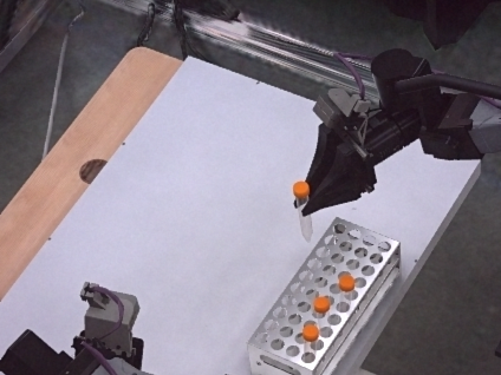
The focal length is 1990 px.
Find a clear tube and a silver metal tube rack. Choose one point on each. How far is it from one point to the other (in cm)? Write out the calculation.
Clear tube: at (306, 221), depth ≈ 260.8 cm
Silver metal tube rack: at (277, 359), depth ≈ 262.7 cm
Difference in the image plane ≈ 18.7 cm
Depth difference = 262.7 - 260.8 = 1.9 cm
Distance = √(difference in the image plane² + depth difference²) = √(18.7² + 1.9²) = 18.8 cm
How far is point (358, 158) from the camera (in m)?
2.570
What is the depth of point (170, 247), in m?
2.846
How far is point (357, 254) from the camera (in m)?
2.758
